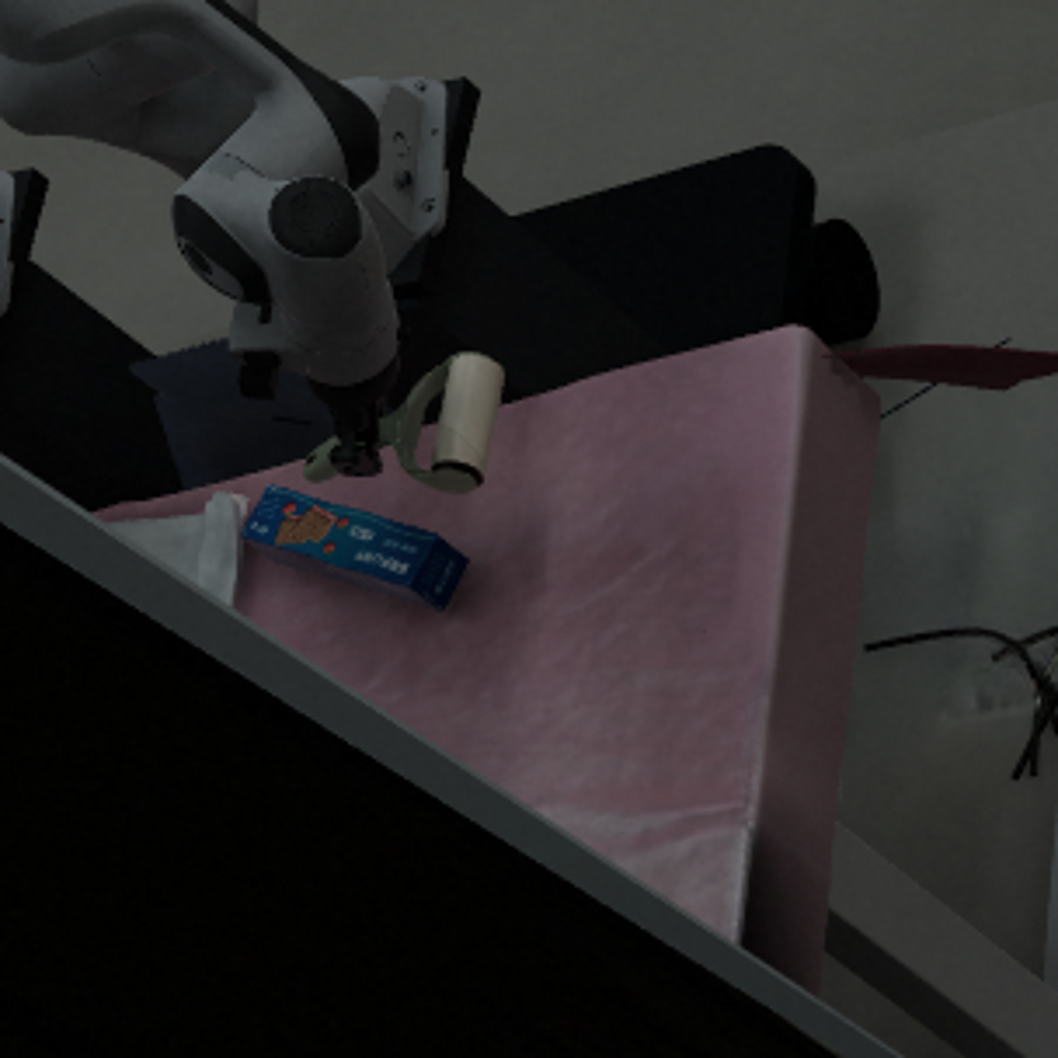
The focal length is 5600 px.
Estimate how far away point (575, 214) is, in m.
5.532
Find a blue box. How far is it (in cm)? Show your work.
Location: (395, 551)
Edge pixels: (344, 582), (365, 512)
Apparent size = sqrt((365 - 344)**2 + (582 - 512)**2) = 73 px
Physical size ~ 6.2 cm
Depth = focal length * physical size / apparent size = 5600 * 6.2 / 73 = 475.6 cm
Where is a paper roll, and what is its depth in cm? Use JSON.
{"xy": [475, 384], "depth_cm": 442.4}
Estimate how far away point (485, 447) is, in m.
4.407
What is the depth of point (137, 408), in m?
5.219
